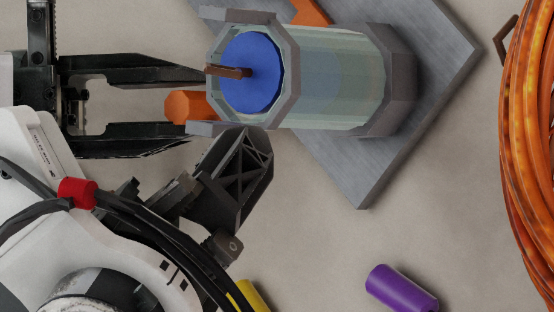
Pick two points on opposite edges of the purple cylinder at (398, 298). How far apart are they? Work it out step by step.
Physical size ≈ 1.6 cm
Endpoints: (390, 310), (411, 281)
Size in the image = √((411 − 390)² + (310 − 281)²) = 36 px
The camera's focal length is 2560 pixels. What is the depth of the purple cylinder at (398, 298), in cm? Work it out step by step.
Distance from the camera = focal length × physical size ÷ size in the image = 2560 × 1.6 ÷ 36 = 113.8 cm
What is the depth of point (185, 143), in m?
1.22
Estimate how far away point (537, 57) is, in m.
1.04
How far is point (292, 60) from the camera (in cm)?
110.7
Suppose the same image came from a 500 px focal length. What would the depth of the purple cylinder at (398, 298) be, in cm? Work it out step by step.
Distance from the camera = focal length × physical size ÷ size in the image = 500 × 1.6 ÷ 36 = 22.2 cm
